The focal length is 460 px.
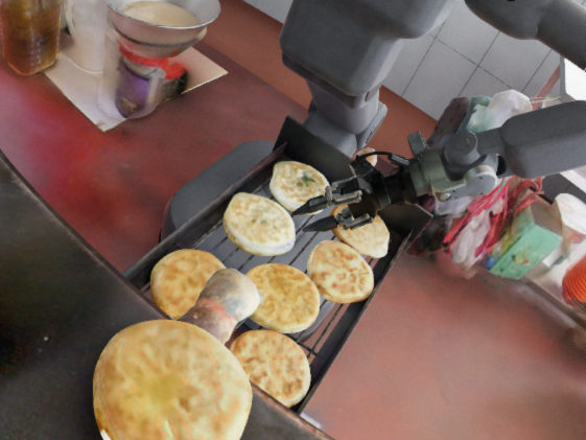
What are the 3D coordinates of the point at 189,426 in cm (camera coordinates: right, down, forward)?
(-7.4, 14.5, 29.6)

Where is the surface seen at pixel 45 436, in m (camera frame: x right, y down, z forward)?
(-0.191, 0.166, 0.292)

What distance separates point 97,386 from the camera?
0.295 m

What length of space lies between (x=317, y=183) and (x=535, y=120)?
1.349 feet

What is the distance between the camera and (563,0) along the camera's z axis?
0.547 m

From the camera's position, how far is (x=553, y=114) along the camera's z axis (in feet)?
1.961

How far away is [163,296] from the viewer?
2.026 feet

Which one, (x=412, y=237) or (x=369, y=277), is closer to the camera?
(x=369, y=277)

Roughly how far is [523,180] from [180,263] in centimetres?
134.6

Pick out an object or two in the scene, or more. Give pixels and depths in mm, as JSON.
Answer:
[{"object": "big oil bottle", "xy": [33, 45], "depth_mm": 1676}, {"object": "round metal container", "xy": [204, 7], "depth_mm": 1660}, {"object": "golden pie", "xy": [148, 369], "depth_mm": 314}]

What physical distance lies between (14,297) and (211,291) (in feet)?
0.707

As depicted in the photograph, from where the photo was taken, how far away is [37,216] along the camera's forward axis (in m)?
0.408

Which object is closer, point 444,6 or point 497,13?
point 497,13

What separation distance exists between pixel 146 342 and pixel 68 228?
166mm

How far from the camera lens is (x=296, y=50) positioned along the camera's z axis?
0.817 metres

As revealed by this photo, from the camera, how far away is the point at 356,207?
74.6 centimetres

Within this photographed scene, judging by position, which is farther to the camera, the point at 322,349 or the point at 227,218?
the point at 227,218

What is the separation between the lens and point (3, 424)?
0.284 m
